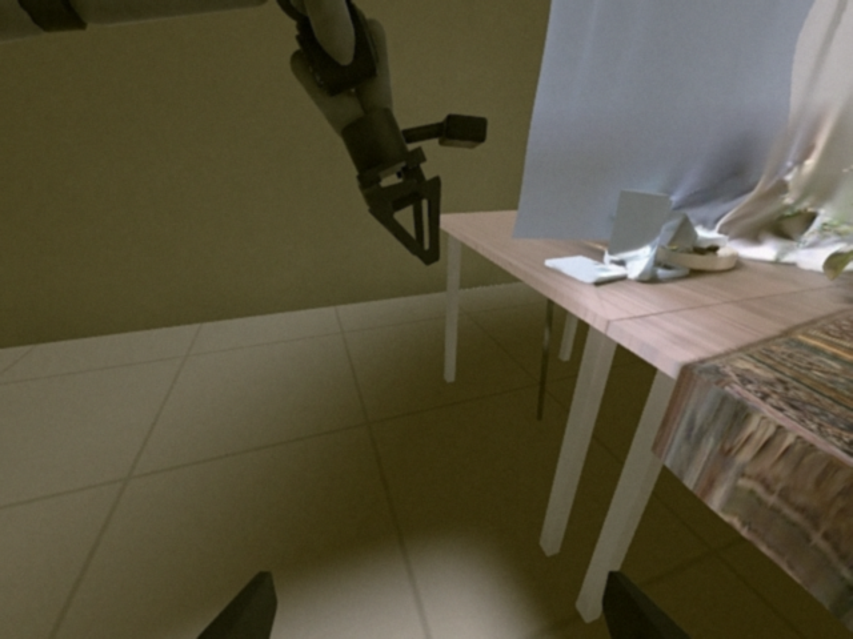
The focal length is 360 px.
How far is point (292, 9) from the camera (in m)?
0.263
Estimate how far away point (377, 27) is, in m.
0.298
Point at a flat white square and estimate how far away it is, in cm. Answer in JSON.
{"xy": [623, 266], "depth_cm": 73.8}
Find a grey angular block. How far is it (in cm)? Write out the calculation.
Location: (651, 221)
Edges: (645, 279), (663, 194)
Size in pixels = √((663 − 645)² + (279 − 194)²) = 87 px
Real size ≈ 16.4 cm
Depth = focal length × real size ÷ size in pixels = 360 × 16.4 ÷ 87 = 67.9 cm
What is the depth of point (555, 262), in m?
0.795
